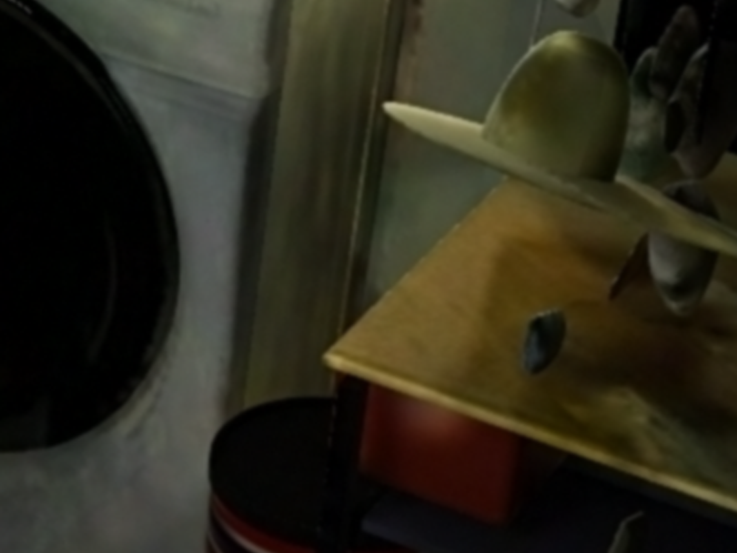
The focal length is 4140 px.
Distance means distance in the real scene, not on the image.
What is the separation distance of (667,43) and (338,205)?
706mm

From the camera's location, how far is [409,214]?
4241 mm

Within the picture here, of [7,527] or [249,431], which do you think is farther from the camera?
[7,527]

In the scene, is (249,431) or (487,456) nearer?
(487,456)

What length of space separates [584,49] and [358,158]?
101.8cm

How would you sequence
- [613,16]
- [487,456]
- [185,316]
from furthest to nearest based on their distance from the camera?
[185,316], [613,16], [487,456]

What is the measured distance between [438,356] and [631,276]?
241 mm

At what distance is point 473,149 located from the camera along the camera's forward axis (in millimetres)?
3422

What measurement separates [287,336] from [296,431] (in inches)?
8.07

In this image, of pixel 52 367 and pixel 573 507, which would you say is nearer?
pixel 573 507

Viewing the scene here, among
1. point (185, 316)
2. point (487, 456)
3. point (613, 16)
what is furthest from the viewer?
point (185, 316)

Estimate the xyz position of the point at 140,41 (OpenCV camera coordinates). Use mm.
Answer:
(-231, -239, 4200)

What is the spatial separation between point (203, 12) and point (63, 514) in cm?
65.9

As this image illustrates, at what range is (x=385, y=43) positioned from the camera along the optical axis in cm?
411.5

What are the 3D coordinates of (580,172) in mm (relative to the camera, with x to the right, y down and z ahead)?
(177, -87, 3463)

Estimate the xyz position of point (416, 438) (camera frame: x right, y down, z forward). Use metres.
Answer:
(0.042, 0.141, 3.602)

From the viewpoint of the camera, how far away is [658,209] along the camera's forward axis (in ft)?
11.38

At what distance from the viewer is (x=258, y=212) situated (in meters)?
4.27

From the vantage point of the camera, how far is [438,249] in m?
3.74

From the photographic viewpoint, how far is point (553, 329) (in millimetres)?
3589

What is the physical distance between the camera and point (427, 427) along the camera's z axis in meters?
3.59

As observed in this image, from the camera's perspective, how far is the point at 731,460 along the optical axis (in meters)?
3.49

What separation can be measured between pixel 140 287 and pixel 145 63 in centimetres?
24.6
